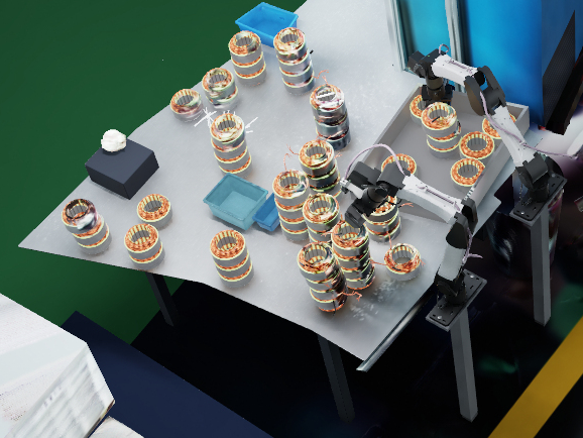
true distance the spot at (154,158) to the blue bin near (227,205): 0.32 metres
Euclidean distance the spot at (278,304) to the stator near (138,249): 0.48 metres
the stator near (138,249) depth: 4.33 metres
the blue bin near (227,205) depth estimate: 4.52 metres
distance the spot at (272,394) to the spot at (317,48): 1.25 metres
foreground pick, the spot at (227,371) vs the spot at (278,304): the spot at (278,304)
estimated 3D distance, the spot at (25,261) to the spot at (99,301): 0.39 metres
